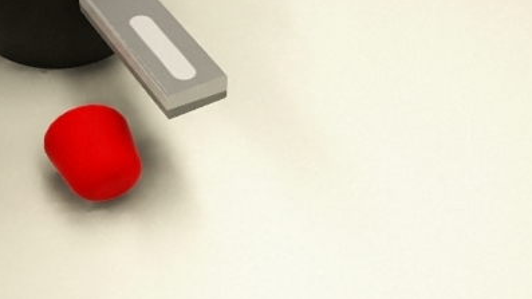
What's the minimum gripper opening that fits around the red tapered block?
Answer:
3.2 cm
